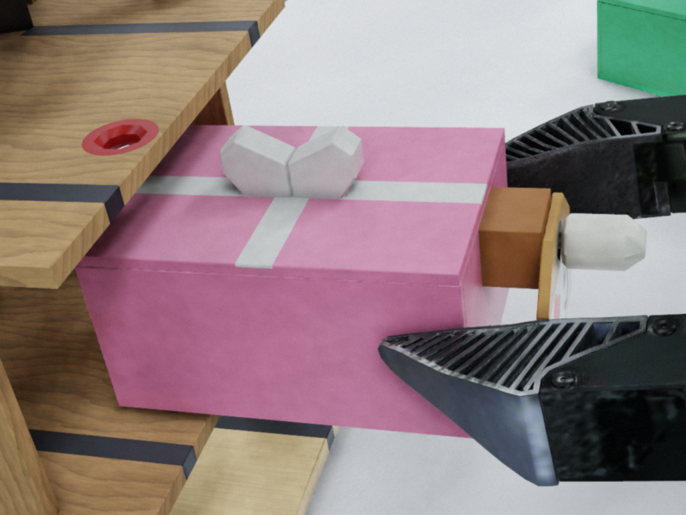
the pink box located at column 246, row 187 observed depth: 297 millimetres
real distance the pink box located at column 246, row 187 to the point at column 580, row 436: 116 millimetres
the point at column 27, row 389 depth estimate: 333 millimetres
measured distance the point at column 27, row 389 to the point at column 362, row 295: 126 millimetres
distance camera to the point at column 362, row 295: 266 millimetres
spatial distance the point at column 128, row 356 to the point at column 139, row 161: 63 millimetres
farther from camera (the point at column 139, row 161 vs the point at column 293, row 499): the point at column 293, row 499
